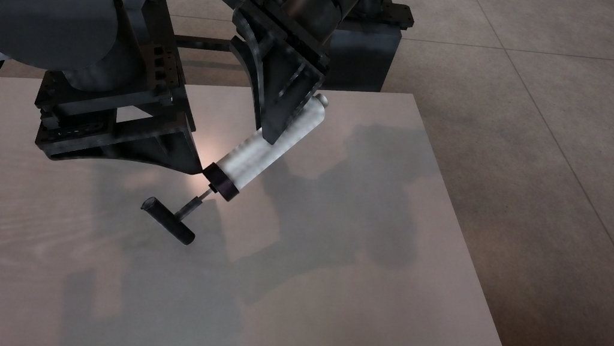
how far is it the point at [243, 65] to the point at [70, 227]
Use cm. 26.3 cm
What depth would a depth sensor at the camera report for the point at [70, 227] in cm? 36.2 cm
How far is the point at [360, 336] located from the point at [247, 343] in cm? 11.3 cm
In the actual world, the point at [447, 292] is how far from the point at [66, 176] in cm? 47.1 cm
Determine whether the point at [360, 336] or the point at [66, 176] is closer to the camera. The point at [360, 336]
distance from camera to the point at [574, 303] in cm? 115.6 cm
